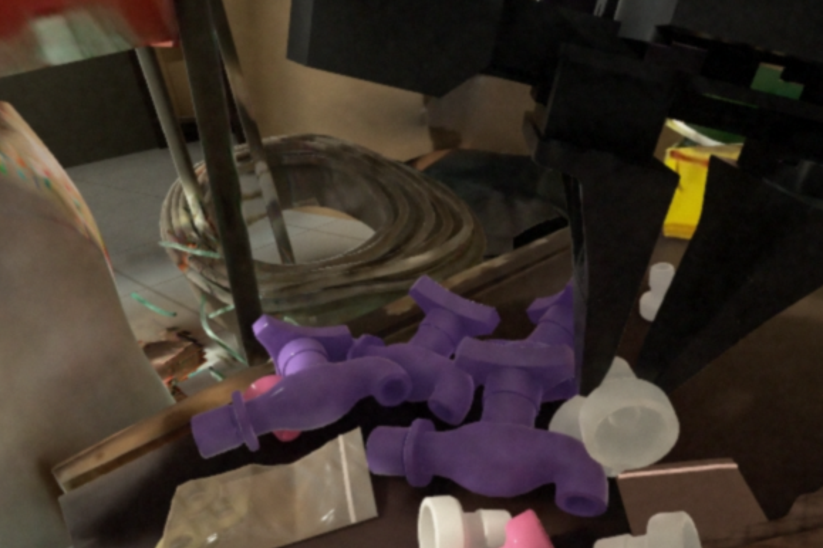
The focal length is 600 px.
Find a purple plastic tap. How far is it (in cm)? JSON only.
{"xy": [323, 393], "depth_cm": 25.6}
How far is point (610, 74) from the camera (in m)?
0.120
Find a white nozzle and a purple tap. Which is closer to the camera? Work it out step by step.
White nozzle: at (624, 418), depth ≈ 16.7 cm
Purple tap: at (509, 374), depth ≈ 23.6 cm
Depths: 16.7 < 23.6
Answer: white nozzle
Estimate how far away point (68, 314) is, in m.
0.304
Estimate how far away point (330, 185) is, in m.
0.725
